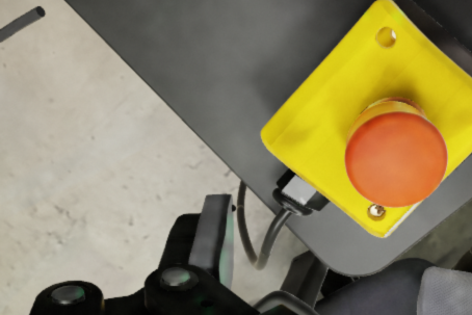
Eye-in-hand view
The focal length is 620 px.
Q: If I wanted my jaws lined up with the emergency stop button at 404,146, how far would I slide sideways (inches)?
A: 0.6 inches to the right
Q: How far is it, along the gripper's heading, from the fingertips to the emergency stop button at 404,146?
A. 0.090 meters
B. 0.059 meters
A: B. 0.059 meters
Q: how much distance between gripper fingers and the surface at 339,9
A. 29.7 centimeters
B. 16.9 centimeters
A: B. 16.9 centimeters
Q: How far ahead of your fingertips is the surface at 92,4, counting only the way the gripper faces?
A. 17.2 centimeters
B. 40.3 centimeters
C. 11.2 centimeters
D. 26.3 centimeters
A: A. 17.2 centimeters
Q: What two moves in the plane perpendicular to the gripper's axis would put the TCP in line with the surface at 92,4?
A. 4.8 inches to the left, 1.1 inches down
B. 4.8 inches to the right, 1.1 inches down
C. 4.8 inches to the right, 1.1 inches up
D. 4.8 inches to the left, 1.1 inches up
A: D. 4.8 inches to the left, 1.1 inches up
